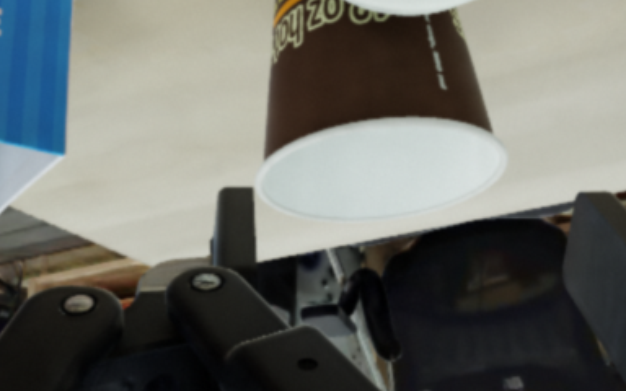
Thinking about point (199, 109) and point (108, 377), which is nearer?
point (108, 377)

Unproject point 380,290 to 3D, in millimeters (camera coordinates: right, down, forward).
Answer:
(137, 193, 1661)

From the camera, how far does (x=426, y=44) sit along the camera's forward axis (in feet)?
0.888

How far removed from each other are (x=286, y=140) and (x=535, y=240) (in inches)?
60.51

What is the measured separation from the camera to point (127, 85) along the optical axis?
42.9cm

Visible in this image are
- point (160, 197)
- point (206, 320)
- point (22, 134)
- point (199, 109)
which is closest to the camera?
point (206, 320)

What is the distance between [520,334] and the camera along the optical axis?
66.11 inches

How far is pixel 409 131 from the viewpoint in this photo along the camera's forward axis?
0.335 metres

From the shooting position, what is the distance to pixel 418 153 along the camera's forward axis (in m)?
0.332

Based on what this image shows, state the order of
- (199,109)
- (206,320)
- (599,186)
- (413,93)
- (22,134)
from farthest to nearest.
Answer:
1. (599,186)
2. (199,109)
3. (22,134)
4. (413,93)
5. (206,320)

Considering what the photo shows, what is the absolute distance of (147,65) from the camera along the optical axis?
16.24 inches

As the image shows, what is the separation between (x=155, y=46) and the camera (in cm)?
39.6

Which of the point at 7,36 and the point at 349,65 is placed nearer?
the point at 349,65

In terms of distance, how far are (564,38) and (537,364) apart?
133.9cm

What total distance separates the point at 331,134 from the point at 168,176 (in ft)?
1.020

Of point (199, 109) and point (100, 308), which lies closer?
point (100, 308)

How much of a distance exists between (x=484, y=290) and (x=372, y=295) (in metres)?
0.249

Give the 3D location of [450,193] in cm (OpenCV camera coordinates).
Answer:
(5.3, -0.1, 32.0)

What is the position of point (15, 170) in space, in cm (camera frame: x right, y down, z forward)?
(-12.2, -1.0, 32.9)

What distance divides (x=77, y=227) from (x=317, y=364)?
1.835 ft

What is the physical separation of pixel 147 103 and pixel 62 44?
0.487 feet

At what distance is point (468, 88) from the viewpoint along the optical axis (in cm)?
27.4

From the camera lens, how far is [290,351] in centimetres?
9.8
